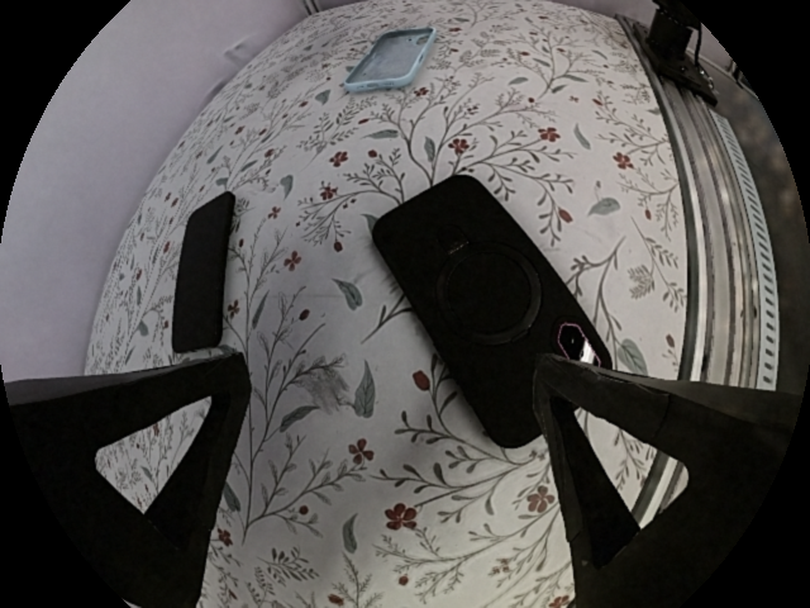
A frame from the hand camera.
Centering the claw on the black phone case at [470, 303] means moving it 0.038m to the right and 0.000m up.
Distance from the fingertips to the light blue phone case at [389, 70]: 0.309m.
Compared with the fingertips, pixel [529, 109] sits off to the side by 0.110m to the right.
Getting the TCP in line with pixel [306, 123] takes 0.094m to the left and 0.139m up.
